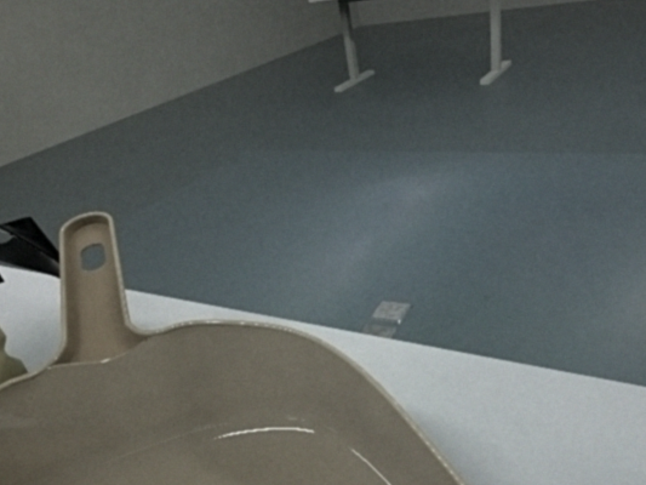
Prompt: How far off is the spot at pixel (x=43, y=264) from whoever took this picture (m)? Format: JSON
Response: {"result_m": 0.37}

Prompt: Compared with the spot at pixel (x=316, y=281), is the spot at pixel (x=499, y=448) closer to the camera? Format: JSON
Response: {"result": true}

Prompt: I want the one farther from the camera, the spot at pixel (x=594, y=307) or the spot at pixel (x=339, y=277). Format: JSON
Response: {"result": "spot at pixel (x=339, y=277)"}

Prompt: Compute the depth of the spot at pixel (x=474, y=303) in camera coordinates. [m] Format: JSON
Response: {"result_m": 1.64}

Prompt: Tell me the distance from the viewpoint to the spot at pixel (x=367, y=479). [m] Format: JSON
Response: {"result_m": 0.23}

